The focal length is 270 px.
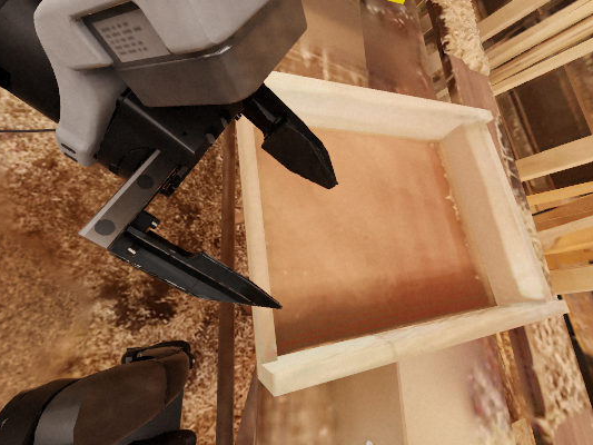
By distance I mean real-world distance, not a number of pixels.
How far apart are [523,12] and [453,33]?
0.499 m

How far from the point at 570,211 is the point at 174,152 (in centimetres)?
122.8

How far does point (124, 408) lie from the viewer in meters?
0.387

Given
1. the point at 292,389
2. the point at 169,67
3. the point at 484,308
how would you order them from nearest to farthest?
1. the point at 169,67
2. the point at 292,389
3. the point at 484,308

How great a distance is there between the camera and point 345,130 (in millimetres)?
454

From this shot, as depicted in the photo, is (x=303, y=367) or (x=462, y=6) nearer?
(x=303, y=367)

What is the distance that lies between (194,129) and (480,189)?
512 mm

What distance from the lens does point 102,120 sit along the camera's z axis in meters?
0.095

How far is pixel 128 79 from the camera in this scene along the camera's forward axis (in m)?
0.074

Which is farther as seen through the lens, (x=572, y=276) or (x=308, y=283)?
(x=572, y=276)

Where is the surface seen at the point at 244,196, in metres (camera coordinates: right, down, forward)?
(-0.065, -0.033, 0.349)

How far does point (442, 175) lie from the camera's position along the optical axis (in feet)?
1.629

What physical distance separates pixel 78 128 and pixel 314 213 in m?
0.308

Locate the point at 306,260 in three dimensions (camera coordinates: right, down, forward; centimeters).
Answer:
(1.5, 5.2, 36.0)

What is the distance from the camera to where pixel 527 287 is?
1.296ft

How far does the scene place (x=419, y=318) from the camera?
386mm

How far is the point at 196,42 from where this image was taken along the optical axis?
5.2 cm

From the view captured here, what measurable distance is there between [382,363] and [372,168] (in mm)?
295

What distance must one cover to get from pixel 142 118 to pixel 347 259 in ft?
1.065

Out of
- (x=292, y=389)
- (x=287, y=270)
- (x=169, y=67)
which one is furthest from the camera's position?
(x=287, y=270)

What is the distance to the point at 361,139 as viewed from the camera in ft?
1.507

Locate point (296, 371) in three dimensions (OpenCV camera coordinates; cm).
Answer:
(0.1, 13.4, 24.4)
